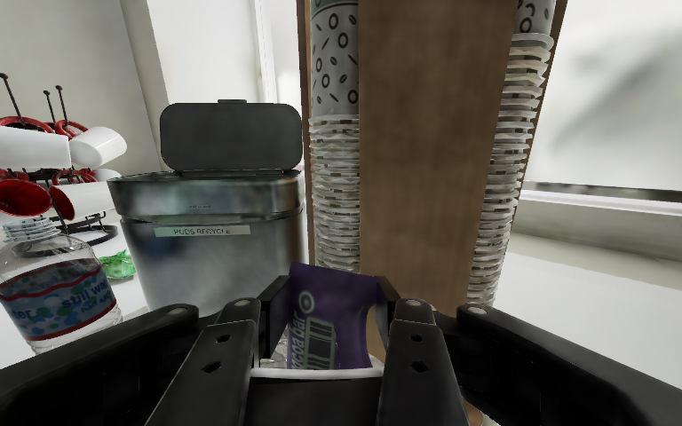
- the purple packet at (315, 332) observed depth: 10.1 centimeters
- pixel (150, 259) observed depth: 29.0 centimeters
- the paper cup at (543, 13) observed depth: 14.6 centimeters
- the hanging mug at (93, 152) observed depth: 56.0 centimeters
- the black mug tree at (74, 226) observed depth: 57.5 centimeters
